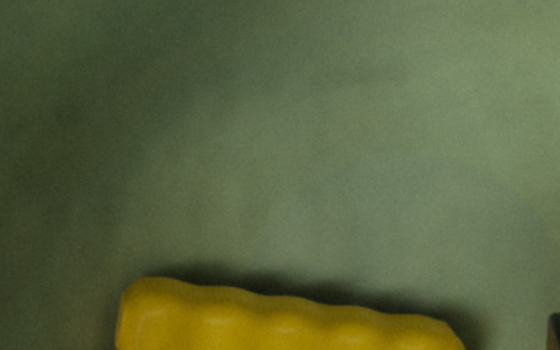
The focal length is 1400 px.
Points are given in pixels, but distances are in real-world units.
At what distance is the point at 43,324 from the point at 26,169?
2.6cm

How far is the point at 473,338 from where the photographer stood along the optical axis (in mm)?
211

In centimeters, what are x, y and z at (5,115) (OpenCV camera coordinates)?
(-3.1, -0.7, 16.4)

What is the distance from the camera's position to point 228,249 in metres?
0.205

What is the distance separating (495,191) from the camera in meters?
0.205

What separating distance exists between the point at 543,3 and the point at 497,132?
24 mm

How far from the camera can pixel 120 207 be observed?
196 millimetres

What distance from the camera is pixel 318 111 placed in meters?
0.199

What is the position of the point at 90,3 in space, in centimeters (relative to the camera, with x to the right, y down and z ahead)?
(-2.0, -1.9, 15.4)

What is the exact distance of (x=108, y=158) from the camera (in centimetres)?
19.0

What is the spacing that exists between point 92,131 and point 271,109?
0.087 feet

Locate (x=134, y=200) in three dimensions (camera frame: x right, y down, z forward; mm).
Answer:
(-20, 3, 197)

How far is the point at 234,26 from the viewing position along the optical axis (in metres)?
0.184

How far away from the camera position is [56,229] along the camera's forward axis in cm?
19.0

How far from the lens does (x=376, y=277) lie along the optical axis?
208 mm
